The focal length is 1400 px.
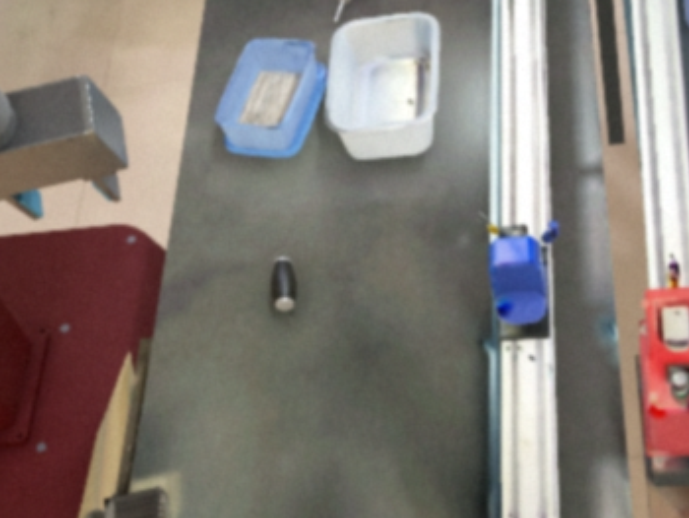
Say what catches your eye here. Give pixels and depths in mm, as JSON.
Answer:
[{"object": "dark ribbed clamp", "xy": [130, 509], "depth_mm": 1086}]

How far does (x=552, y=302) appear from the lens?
3.659 feet

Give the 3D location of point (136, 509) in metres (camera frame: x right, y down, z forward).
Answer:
(-0.162, 0.195, 1.088)

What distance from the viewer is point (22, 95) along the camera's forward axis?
96.1 cm

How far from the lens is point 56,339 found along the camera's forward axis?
1803 mm

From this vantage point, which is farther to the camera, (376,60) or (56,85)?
(376,60)

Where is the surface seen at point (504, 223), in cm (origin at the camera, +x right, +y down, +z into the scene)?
(13.0, -2.9, 115.3)

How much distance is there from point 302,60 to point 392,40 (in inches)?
3.50

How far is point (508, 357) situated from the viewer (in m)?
1.075

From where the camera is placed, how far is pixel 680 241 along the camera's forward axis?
111.0cm

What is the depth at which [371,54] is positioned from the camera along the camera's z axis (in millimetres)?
1344

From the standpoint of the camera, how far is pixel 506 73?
4.113 feet

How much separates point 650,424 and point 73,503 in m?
0.873

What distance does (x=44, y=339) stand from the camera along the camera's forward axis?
1.792m

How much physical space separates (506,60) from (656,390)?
1.332 feet

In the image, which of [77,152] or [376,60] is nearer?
[77,152]

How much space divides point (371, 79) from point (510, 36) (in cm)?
13.8
